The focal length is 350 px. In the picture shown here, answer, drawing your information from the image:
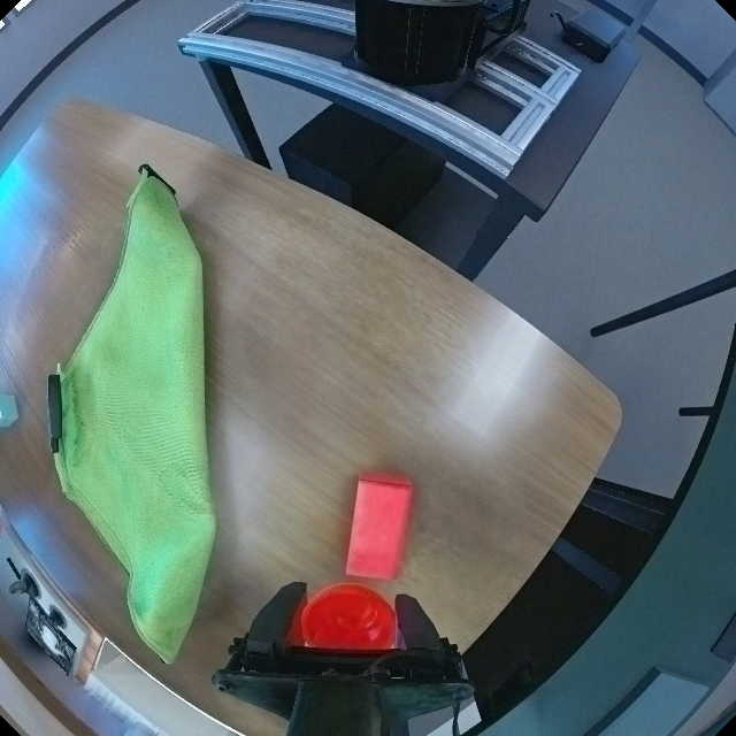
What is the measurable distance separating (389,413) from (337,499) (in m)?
0.063

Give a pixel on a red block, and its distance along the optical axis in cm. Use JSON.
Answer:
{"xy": [374, 516], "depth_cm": 17.8}

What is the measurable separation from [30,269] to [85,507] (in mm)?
248

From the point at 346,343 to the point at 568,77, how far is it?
327 mm

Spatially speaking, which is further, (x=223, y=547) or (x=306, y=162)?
(x=306, y=162)

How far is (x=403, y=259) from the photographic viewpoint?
0.222m

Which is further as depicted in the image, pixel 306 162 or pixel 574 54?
pixel 306 162

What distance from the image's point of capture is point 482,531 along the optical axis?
201 millimetres

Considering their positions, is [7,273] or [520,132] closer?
[520,132]

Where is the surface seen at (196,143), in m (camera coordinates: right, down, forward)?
(-0.152, -0.199, 0.238)

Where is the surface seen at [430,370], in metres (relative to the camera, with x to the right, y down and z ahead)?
(0.039, 0.002, 0.213)

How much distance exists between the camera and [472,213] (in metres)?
0.831

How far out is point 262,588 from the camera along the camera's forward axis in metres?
0.198

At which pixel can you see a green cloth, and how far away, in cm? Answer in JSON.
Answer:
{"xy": [131, 391], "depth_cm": 20.1}

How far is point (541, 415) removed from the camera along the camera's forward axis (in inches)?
8.24

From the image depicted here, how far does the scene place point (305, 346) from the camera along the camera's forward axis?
0.216m

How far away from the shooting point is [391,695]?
8.7cm

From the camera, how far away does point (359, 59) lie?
18.9 centimetres

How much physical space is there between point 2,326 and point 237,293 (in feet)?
0.996
